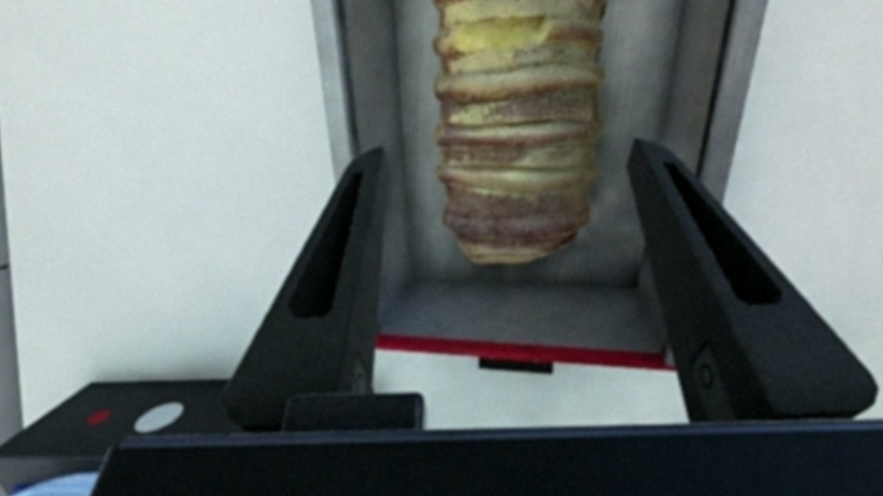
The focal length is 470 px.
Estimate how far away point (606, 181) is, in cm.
22.2
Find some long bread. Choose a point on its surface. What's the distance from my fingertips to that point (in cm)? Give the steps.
Where the fingertips would meet: pixel (508, 163), depth ≈ 11.9 cm
Long bread: pixel (532, 180), depth ≈ 19.0 cm
Ahead = object depth - fingertip depth = 19.0 - 11.9 = 7.1 cm
Right of the fingertips ≈ 1.7 cm
Down from the fingertips ≈ -1.3 cm
Total distance = √(ahead² + right² + down²) = √(7.1² + 1.7² + (-1.3)²) = 7.4 cm
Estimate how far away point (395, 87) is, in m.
0.212
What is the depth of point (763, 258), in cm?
8.6
